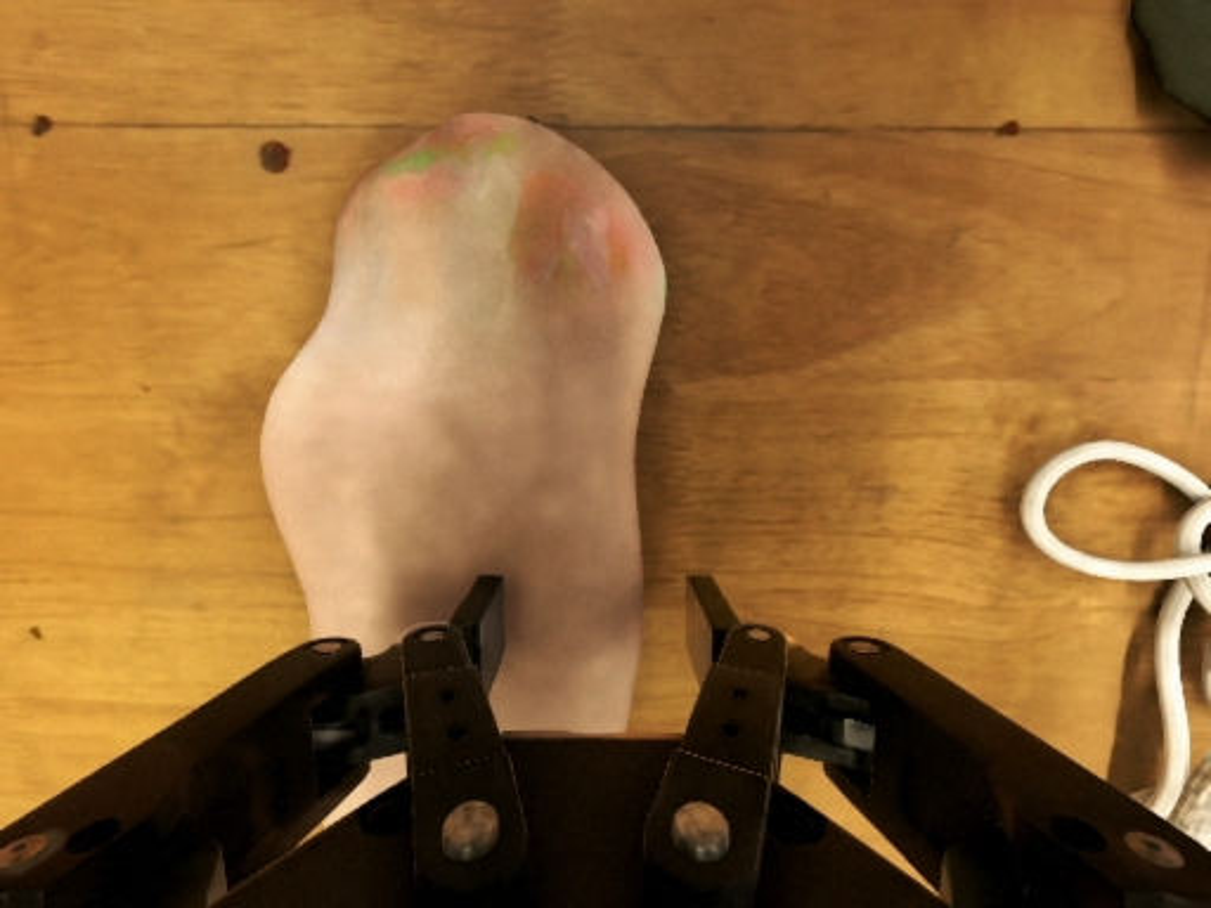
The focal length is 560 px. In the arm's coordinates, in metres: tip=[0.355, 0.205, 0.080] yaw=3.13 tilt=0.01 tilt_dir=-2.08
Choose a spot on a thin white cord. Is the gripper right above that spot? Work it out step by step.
Thin white cord: pixel (1186, 547)
Where the gripper would land: (598, 572)
Offset right in the picture ~ 0.175 m
Offset up in the picture ~ 0.014 m
Picture right, in the arm's axes = (cos(yaw), sin(yaw)) = (cos(3.13), sin(3.13)) = (-1.000, 0.012)
Picture up, in the arm's axes = (-sin(yaw), cos(yaw)) = (-0.012, -1.000)
Move = offset right * picture right + offset up * picture up = 0.175 * (-1.000, 0.012) + 0.014 * (-0.012, -1.000) = (-0.175, -0.012) m
Target = tip + move = (0.355, 0.205) + (-0.175, -0.012) = (0.180, 0.193) m
Length of the move = sqrt((-0.175)**2 + (-0.012)**2) = 0.175 m
Lined up (within 0.02 m)? 0.175 >= 0.02, so no
